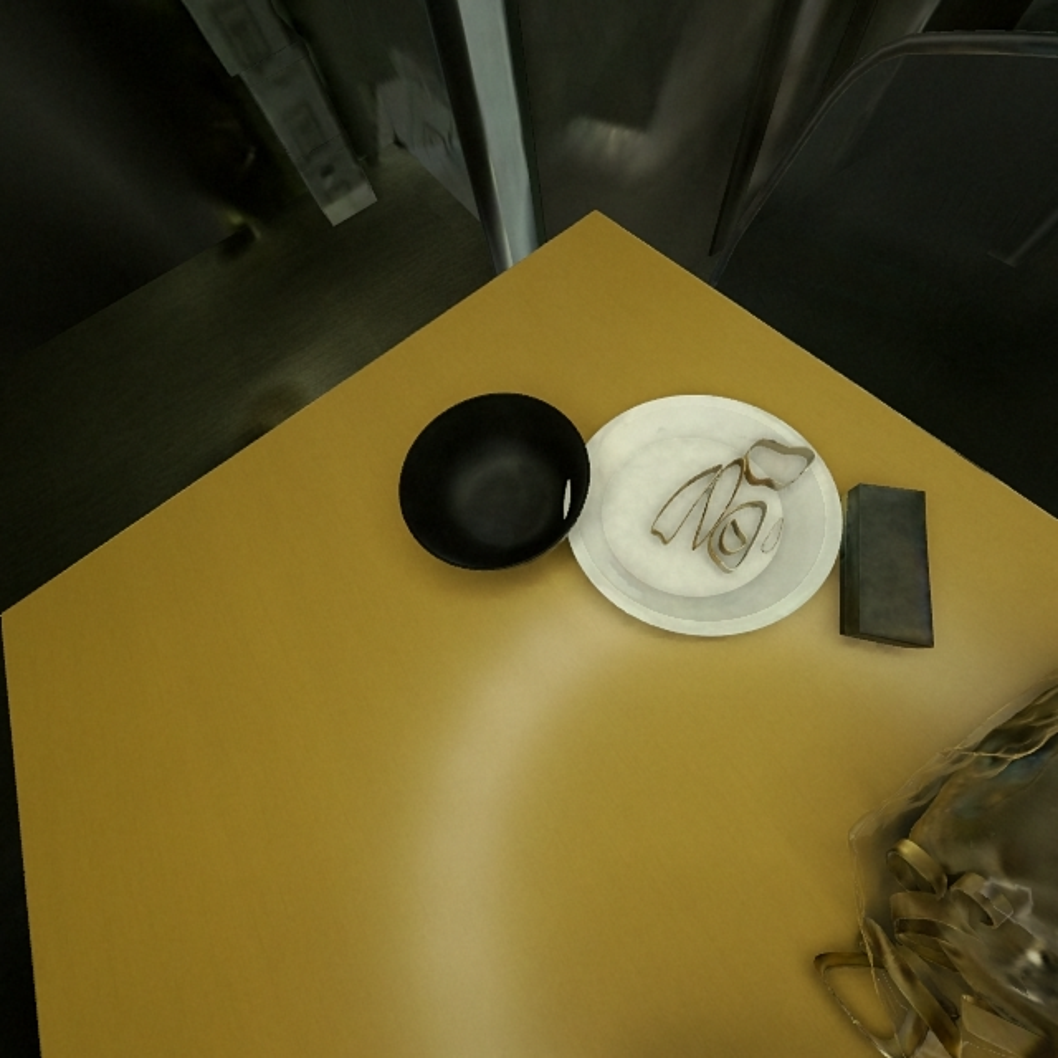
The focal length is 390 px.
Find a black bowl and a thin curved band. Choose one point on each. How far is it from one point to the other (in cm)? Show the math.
Black bowl: pixel (465, 518), depth ≈ 40.0 cm
Thin curved band: pixel (771, 445), depth ≈ 35.6 cm
Offset in the image plane ≈ 29.4 cm
Depth offset = 40.0 - 35.6 = 4.4 cm
Total distance = √(offset in the image plane² + depth offset²) = √(29.4² + 4.4²) = 29.7 cm
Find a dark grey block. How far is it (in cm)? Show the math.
Location: (876, 607)
Edge pixels: (886, 486), (886, 644)
Span in pixels = 644 - 486 = 158 px
Real span ≈ 12.8 cm
Depth = focal length × real span / span in pixels = 390 × 12.8 / 158 = 31.6 cm
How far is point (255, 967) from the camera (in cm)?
30.6
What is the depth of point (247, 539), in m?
0.446
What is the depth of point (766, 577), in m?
0.332
